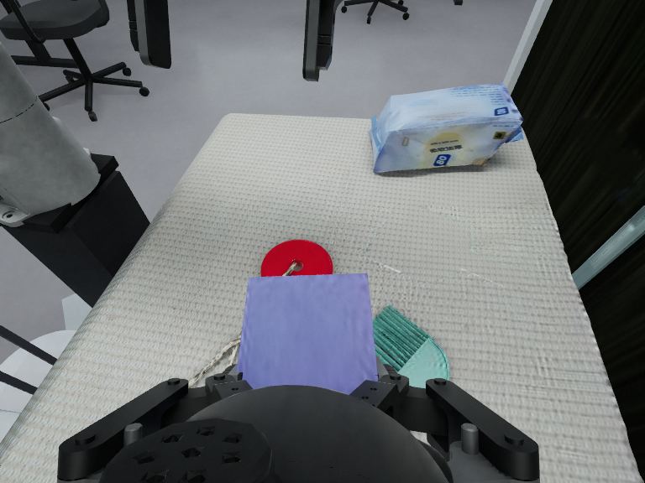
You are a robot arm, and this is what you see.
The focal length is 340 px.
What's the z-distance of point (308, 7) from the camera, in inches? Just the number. 7
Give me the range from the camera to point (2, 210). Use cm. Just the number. 51
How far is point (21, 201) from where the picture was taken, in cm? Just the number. 49
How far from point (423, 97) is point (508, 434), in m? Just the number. 0.60
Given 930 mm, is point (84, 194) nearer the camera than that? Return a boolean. True
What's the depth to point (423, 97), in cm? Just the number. 60
